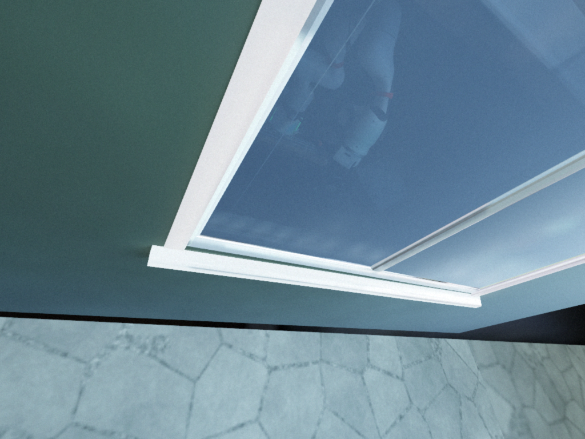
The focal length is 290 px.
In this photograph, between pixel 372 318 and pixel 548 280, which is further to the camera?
pixel 372 318

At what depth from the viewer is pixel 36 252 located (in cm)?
81.9

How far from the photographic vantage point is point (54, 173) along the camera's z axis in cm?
56.4

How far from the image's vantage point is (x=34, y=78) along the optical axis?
1.332ft

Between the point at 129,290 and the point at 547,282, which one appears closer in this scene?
the point at 129,290

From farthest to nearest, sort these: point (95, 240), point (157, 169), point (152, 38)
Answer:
point (95, 240) > point (157, 169) > point (152, 38)

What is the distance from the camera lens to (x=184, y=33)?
0.372 m

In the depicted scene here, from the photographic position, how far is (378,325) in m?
2.095

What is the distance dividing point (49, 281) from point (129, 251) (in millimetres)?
404

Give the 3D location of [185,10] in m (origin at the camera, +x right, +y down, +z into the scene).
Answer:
(-0.131, -0.256, 0.351)

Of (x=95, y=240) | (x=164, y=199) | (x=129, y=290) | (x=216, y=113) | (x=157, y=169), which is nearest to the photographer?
(x=216, y=113)

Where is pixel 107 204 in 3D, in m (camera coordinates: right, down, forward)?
(-0.427, -0.035, 0.659)

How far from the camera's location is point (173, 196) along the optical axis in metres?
0.653

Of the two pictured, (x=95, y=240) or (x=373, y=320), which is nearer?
(x=95, y=240)

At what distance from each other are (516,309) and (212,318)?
2.049 metres

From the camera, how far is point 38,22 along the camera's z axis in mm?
349

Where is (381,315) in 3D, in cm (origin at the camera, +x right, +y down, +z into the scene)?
(57.0, 61.8, 183.6)

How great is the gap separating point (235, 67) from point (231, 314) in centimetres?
136.4

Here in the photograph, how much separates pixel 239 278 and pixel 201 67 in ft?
2.729

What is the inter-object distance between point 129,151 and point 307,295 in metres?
1.033

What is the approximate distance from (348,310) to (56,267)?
136.6 cm

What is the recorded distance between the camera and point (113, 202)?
25.73 inches

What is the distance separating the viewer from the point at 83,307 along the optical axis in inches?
49.53
